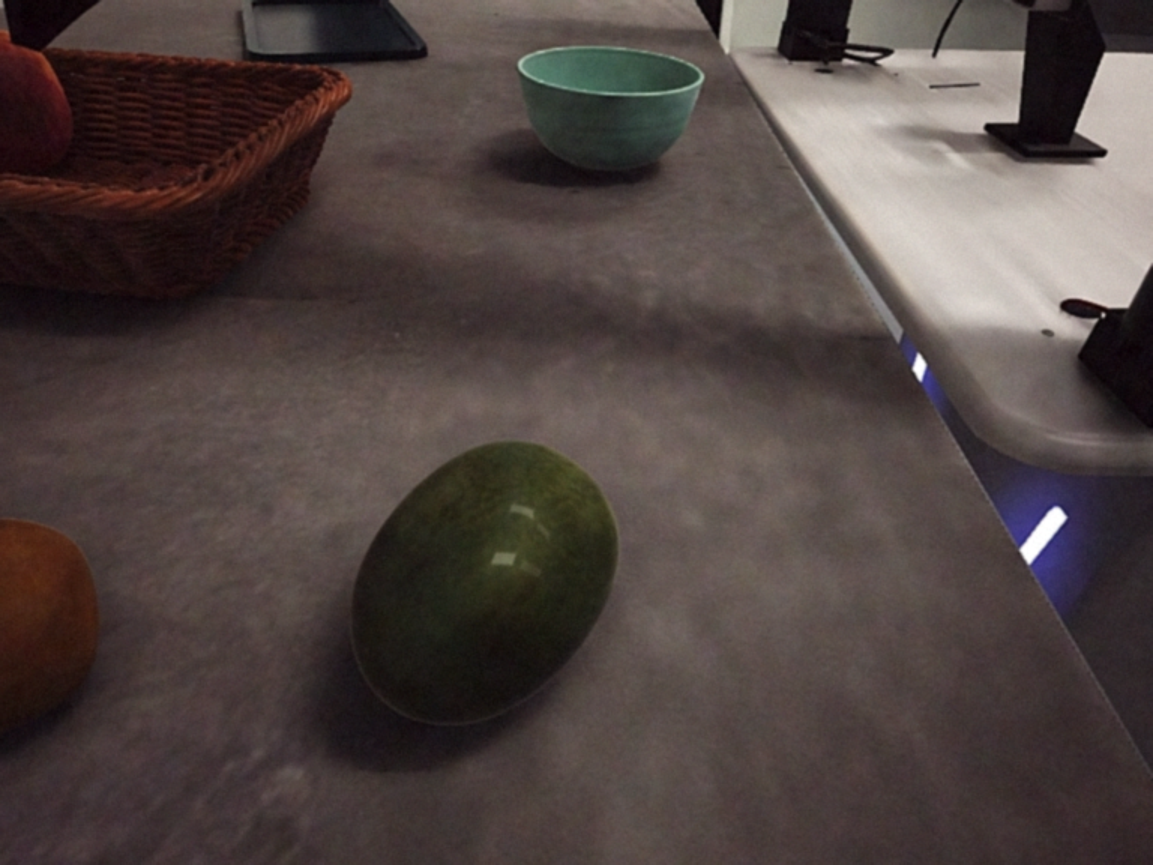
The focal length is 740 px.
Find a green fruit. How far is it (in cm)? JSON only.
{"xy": [442, 641], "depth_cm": 15.8}
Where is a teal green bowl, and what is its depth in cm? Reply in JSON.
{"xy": [607, 101], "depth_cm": 43.5}
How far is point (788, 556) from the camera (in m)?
0.240
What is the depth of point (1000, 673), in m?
0.209
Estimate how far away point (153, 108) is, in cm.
43.7
